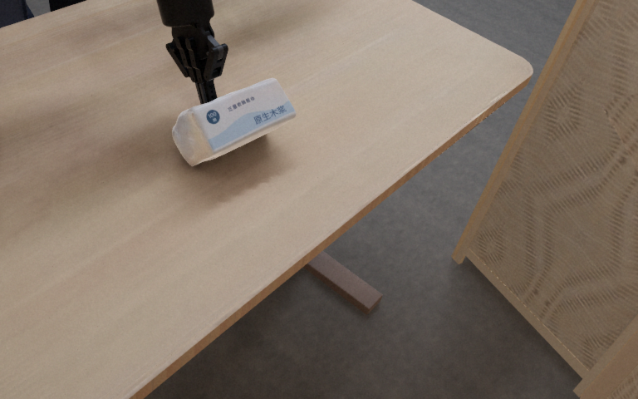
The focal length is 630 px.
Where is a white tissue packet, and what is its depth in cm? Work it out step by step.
Location: (209, 135)
Edge pixels: (176, 145), (286, 95)
Span in pixels = sqrt((286 - 176)^2 + (145 - 95)^2) = 121 px
True span ≈ 17.5 cm
Distance from the camera = focal length * true span / span in pixels = 630 * 17.5 / 121 = 91.1 cm
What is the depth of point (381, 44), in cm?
125.1
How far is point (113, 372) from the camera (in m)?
0.680
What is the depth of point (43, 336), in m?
0.696
